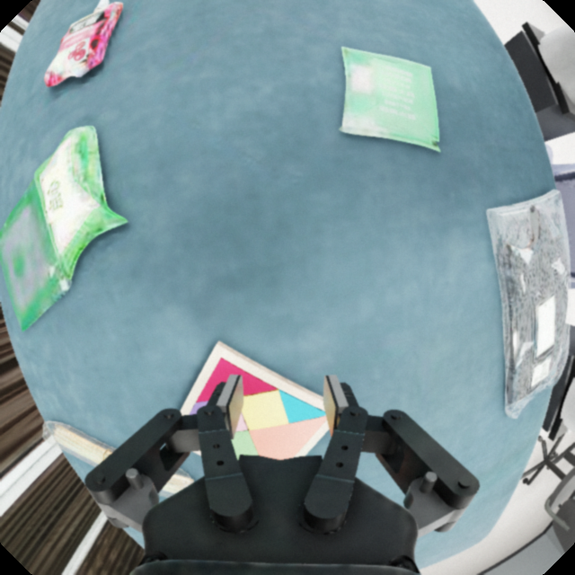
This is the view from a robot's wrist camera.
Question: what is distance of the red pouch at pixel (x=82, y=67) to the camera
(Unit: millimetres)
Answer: 141 millimeters.

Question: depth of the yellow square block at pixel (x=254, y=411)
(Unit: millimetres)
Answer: 200 millimeters.

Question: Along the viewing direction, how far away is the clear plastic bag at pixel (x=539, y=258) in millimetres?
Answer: 174 millimeters.

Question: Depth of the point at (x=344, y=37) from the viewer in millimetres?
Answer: 160 millimeters.

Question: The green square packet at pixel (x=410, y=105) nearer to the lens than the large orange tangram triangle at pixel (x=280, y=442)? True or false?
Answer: True.

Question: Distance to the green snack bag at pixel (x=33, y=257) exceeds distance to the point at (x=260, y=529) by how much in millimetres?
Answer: 129 millimeters.

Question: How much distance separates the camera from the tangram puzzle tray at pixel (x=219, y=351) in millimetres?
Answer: 192 millimeters.

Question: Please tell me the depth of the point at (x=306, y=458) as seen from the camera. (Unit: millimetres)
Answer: 84 millimeters.

